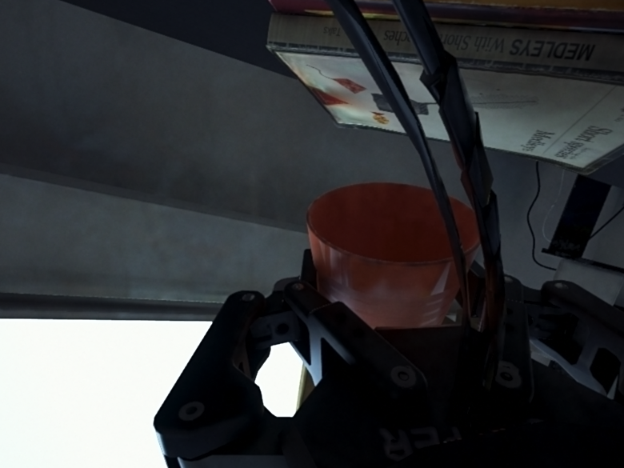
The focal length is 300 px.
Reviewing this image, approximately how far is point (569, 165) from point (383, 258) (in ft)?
0.429

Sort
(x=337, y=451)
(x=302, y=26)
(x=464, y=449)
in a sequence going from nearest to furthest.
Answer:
(x=464, y=449) → (x=337, y=451) → (x=302, y=26)

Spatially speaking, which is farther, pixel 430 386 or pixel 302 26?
pixel 302 26

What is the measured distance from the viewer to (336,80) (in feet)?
0.574

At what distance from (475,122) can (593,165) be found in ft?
0.613

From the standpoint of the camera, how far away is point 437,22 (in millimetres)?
125

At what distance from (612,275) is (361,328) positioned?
0.695 metres

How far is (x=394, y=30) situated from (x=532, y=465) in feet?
0.490

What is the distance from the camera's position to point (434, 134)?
210 mm

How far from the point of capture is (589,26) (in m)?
0.103

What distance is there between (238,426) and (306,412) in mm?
15

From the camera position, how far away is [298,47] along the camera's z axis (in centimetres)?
15.3

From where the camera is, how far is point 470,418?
0.063 meters

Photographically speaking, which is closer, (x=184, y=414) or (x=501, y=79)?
(x=184, y=414)

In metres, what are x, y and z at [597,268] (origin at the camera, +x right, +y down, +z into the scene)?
(0.543, 0.068, 0.534)

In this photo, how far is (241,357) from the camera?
0.303 ft

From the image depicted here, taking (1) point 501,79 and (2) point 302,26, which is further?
(2) point 302,26

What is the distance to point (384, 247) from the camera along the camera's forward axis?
0.590 ft

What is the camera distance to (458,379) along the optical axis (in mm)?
68

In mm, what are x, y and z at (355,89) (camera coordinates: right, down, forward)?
(26, -81, 179)

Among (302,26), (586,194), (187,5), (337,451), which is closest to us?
(337,451)

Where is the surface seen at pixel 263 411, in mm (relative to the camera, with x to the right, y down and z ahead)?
(-12, 45, 74)
